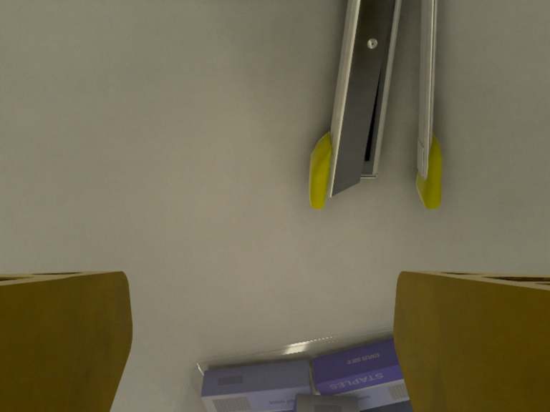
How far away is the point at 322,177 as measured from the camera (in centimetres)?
14.6

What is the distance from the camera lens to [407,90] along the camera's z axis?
5.76 inches

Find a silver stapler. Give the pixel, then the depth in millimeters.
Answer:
(329, 165), 144 millimeters

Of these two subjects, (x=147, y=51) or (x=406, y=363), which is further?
(x=147, y=51)

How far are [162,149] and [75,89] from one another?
3.2 centimetres

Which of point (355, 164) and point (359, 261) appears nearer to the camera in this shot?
point (355, 164)

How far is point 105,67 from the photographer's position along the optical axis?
0.467 feet

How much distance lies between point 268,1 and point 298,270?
0.103 m

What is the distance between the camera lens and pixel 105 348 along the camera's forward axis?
0.244 feet

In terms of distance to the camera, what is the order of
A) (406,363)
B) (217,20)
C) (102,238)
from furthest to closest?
(102,238) > (217,20) > (406,363)

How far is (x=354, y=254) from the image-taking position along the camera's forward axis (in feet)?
0.612

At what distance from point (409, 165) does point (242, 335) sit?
109mm

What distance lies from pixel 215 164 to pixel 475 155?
0.287 feet

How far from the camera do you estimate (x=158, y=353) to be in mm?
224

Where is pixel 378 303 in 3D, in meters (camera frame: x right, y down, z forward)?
(0.044, 0.042, 0.203)

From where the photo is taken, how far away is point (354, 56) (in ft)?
0.418

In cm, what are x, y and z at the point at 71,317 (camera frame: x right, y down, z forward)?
(-2.7, 1.5, 6.2)

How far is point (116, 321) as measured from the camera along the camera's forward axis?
7.9 cm
